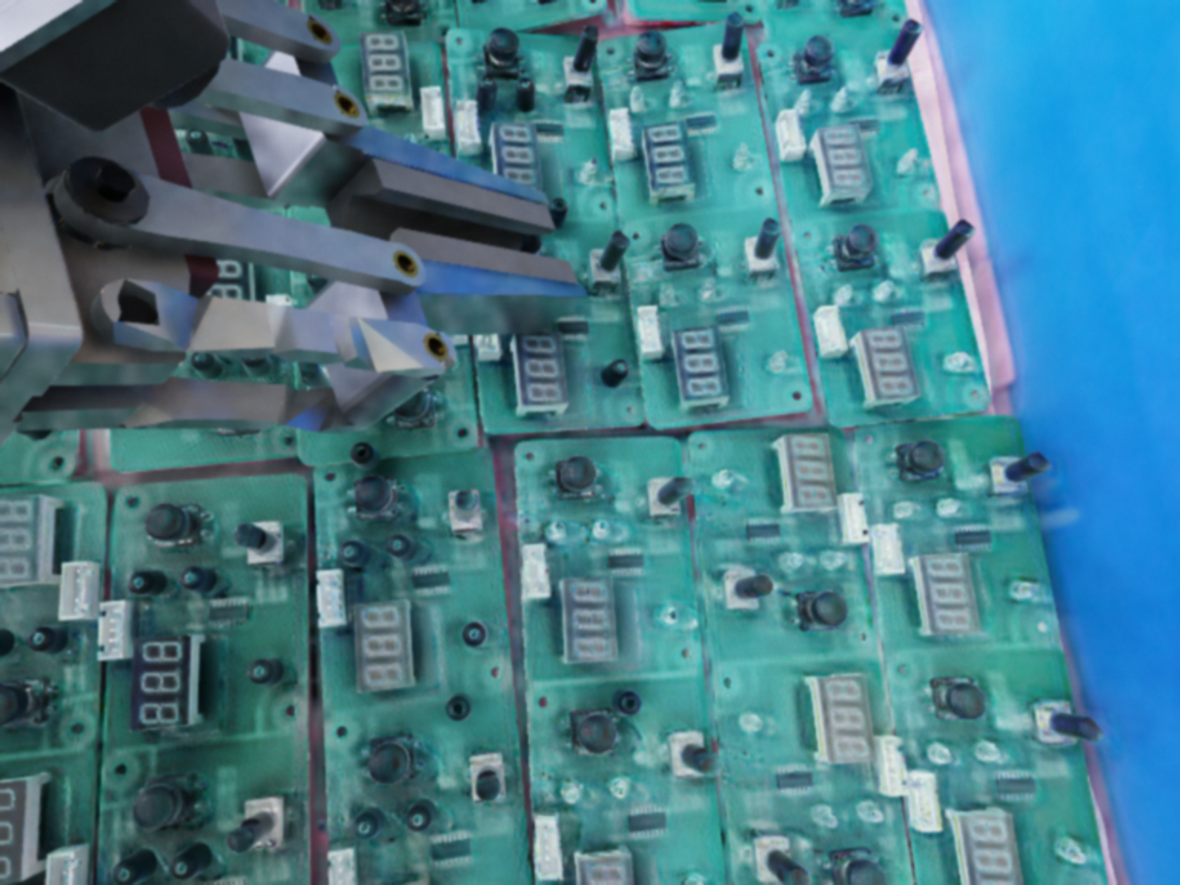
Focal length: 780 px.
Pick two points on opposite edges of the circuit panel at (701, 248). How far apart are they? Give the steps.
Physical size ≈ 13.0 cm
Endpoints: (664, 31), (731, 420)
Size in pixels = √((731 − 664)² + (420 − 31)²) = 395 px
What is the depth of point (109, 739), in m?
0.202
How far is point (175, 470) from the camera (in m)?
0.223
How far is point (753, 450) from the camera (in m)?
0.243
